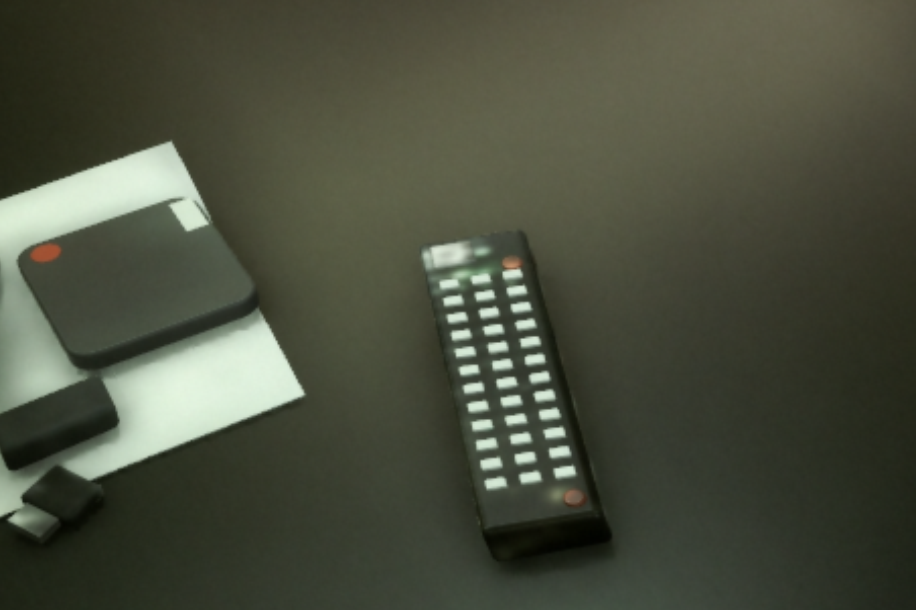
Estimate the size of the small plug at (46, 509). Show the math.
True span ≈ 3.2 cm
Opposite edges: (22, 534), (80, 476)
Span in the image = √((80 − 22)² + (534 − 476)²) = 82 px
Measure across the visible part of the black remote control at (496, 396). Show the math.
True span ≈ 4.6 cm
Opposite edges: (454, 406), (569, 381)
Span in the image = √((569 − 454)² + (406 − 381)²) = 118 px
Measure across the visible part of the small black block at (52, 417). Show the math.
True span ≈ 2.4 cm
Opposite edges: (43, 395), (65, 449)
Span in the image = √((65 − 43)² + (449 − 395)²) = 58 px
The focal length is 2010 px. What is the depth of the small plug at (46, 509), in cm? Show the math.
Distance = focal length × true span / span in the image = 2010 × 3.2 / 82 = 78.4 cm
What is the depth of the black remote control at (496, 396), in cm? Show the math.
Distance = focal length × true span / span in the image = 2010 × 4.6 / 118 = 78.4 cm
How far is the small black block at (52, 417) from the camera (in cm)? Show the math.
Distance = focal length × true span / span in the image = 2010 × 2.4 / 58 = 83.2 cm
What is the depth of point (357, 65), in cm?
97.7
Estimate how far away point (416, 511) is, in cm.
77.0
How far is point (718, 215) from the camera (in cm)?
87.6
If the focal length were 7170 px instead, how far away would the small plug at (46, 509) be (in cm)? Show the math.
Distance = focal length × true span / span in the image = 7170 × 3.2 / 82 = 279.8 cm
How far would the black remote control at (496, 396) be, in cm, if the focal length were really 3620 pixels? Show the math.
Distance = focal length × true span / span in the image = 3620 × 4.6 / 118 = 141.1 cm
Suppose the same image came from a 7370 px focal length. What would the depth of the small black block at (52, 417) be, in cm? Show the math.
Distance = focal length × true span / span in the image = 7370 × 2.4 / 58 = 305.0 cm
